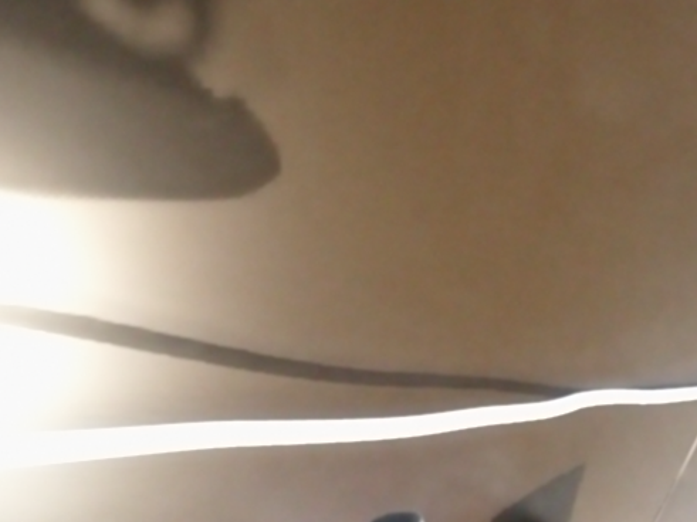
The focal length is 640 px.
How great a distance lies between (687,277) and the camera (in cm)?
16.7

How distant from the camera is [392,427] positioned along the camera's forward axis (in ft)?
0.38

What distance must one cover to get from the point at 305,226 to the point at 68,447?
0.04m

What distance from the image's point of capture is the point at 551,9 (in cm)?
10.4

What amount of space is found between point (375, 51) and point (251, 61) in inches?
0.70

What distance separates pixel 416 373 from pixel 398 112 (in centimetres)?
5.4

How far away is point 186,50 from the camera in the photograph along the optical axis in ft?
0.27

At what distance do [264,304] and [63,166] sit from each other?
0.03 meters

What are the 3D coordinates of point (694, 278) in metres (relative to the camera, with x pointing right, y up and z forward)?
(0.098, -0.005, 0.169)

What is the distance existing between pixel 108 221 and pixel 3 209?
0.43 inches

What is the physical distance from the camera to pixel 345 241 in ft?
0.34

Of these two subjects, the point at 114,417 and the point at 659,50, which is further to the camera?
the point at 659,50

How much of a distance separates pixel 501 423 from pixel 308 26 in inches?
4.14

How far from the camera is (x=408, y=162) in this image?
4.10 inches

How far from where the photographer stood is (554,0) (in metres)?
0.10

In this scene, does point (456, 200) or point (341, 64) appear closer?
point (341, 64)

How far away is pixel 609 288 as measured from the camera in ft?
0.49

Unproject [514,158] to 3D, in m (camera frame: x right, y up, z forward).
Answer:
(0.030, 0.018, 0.115)

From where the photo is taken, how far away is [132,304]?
93 mm

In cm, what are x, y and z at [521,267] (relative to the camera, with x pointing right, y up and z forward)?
(3.6, -0.1, 13.0)
